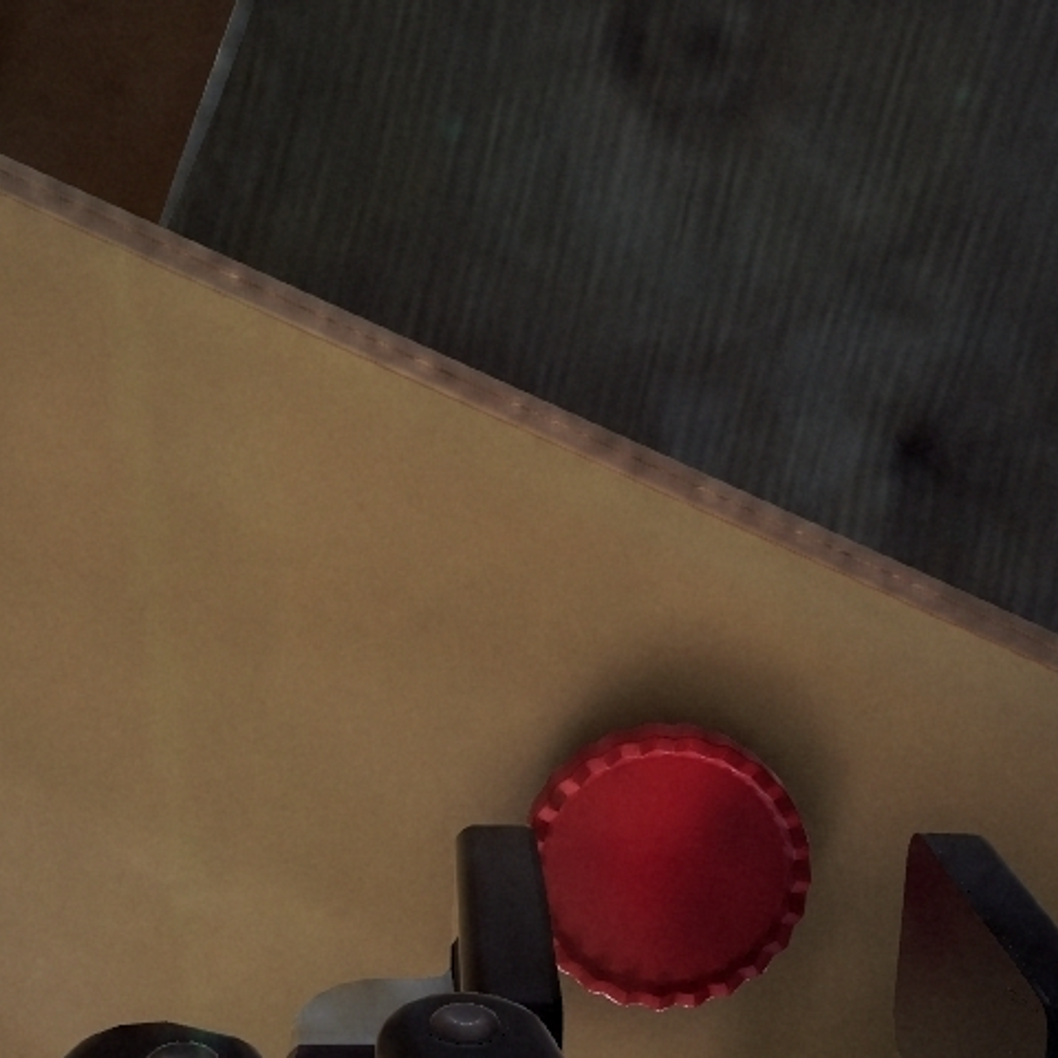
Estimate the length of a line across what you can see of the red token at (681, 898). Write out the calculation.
Physical size ≈ 3.3 cm
Endpoints: (642, 725), (705, 1002)
Size in the image = √((705 - 642)² + (1002 - 725)²) = 284 px
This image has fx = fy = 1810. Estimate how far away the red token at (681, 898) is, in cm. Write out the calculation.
Depth = focal length × physical size / size in the image = 1810 × 3.3 / 284 = 21.0 cm
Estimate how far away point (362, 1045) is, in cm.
12.9
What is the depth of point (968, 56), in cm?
44.2
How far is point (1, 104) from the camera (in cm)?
91.0
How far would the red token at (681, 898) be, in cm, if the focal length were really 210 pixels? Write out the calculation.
Depth = focal length × physical size / size in the image = 210 × 3.3 / 284 = 2.4 cm
